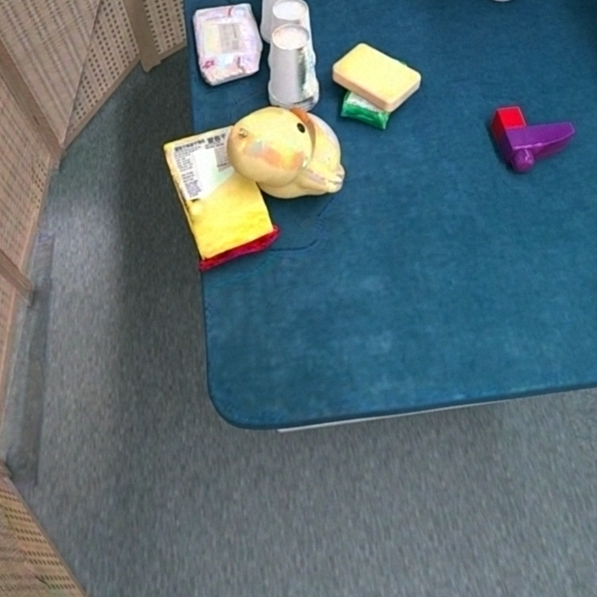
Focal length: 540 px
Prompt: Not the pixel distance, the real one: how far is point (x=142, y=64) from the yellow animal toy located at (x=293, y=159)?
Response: Roughly 155.8 cm

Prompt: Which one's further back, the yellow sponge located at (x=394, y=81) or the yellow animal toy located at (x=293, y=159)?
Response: The yellow sponge

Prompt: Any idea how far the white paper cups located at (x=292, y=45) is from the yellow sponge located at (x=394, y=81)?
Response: Roughly 15.5 cm

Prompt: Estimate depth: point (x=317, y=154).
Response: Roughly 69.1 cm

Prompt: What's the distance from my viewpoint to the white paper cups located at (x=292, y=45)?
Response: Roughly 76.4 cm

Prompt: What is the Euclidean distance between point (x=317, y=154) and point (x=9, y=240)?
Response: Roughly 109.7 cm

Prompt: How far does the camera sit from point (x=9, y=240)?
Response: Roughly 144.2 cm

